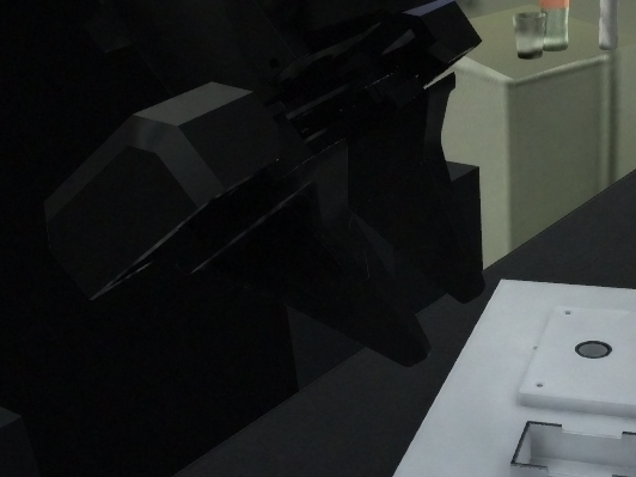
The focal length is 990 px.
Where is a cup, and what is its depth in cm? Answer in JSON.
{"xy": [526, 24], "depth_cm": 204.6}
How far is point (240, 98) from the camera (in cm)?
25.6
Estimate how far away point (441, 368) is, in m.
0.606
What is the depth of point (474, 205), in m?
0.950
